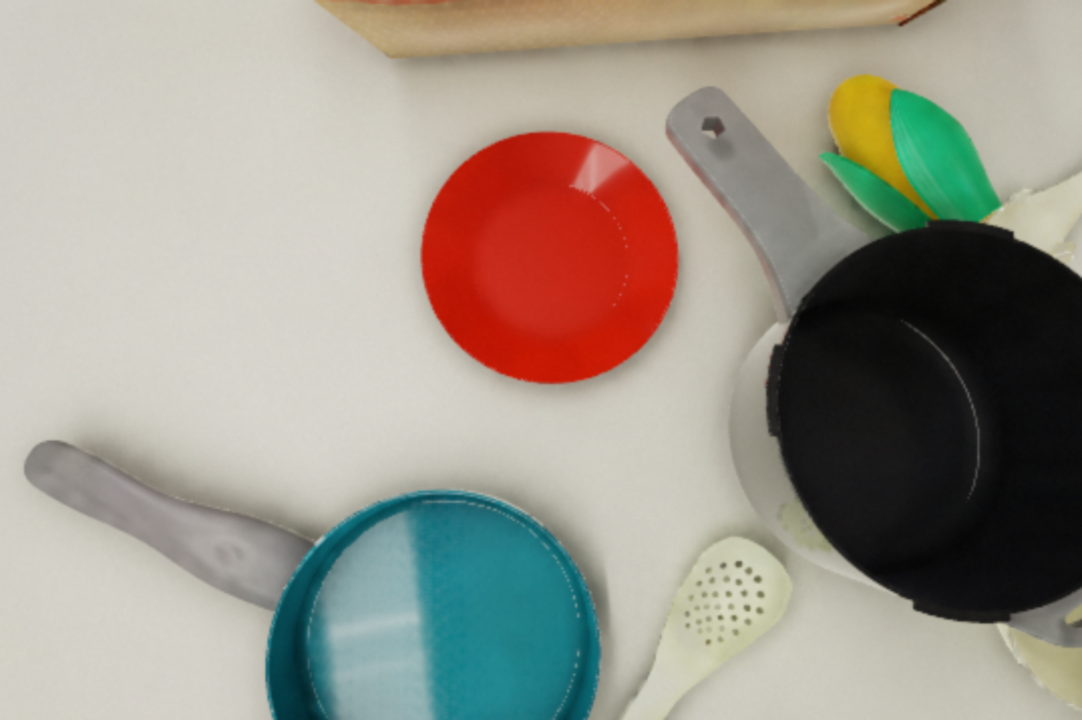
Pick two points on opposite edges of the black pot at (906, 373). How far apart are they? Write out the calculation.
Real span ≈ 11.6 cm
Edge pixels: (810, 560), (974, 221)
Span in pixels = √((974 - 810)² + (560 - 221)²) = 377 px
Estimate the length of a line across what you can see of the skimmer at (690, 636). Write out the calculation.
Real span ≈ 7.0 cm
Edge pixels: (639, 687), (772, 555)
Span in pixels = √((772 - 639)² + (687 - 555)²) = 187 px
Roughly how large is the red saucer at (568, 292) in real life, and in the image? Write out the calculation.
Real span ≈ 9.9 cm
Edge pixels: (459, 167), (640, 347)
Span in pixels = √((640 - 459)² + (347 - 167)²) = 255 px
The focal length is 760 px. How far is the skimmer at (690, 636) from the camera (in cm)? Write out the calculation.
Depth = focal length × real span / span in pixels = 760 × 7.0 / 187 = 28.4 cm
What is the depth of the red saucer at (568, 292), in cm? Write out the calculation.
Depth = focal length × real span / span in pixels = 760 × 9.9 / 255 = 29.5 cm
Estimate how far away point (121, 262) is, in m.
0.288
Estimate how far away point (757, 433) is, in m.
0.240
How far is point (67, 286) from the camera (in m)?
0.286
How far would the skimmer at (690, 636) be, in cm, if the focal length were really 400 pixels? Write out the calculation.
Depth = focal length × real span / span in pixels = 400 × 7.0 / 187 = 15.0 cm
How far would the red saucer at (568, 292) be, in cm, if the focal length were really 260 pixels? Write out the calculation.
Depth = focal length × real span / span in pixels = 260 × 9.9 / 255 = 10.1 cm
